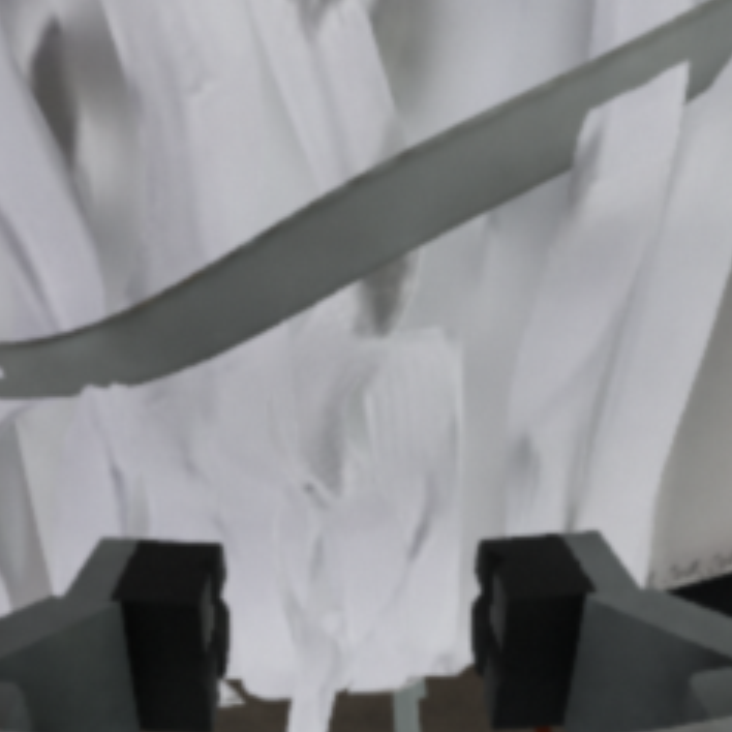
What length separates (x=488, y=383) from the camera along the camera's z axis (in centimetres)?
9.7

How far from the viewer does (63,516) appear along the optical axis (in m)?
0.11

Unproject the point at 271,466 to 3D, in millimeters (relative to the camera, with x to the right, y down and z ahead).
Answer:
(-12, 13, 97)

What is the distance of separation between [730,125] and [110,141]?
68 millimetres

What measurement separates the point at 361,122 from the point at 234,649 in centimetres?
10.9

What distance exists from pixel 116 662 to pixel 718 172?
84 millimetres

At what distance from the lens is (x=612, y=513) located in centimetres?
11.6

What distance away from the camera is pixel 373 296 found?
0.08 meters

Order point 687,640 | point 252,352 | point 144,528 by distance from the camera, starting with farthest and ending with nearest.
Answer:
point 144,528, point 252,352, point 687,640

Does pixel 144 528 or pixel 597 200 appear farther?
pixel 144 528

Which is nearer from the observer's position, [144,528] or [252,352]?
[252,352]

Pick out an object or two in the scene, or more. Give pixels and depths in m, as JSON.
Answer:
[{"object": "loose white strip", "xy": [321, 693], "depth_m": 0.142}, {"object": "grey strip", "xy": [438, 169], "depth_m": 0.069}]

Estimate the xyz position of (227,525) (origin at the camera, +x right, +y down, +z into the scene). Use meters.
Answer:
(-0.019, 0.023, 0.105)

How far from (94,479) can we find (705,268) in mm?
86

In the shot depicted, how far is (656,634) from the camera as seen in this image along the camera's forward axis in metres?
0.07

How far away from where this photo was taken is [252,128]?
67 millimetres

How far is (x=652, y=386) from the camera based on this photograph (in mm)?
100

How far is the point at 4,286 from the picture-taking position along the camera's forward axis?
0.288 feet
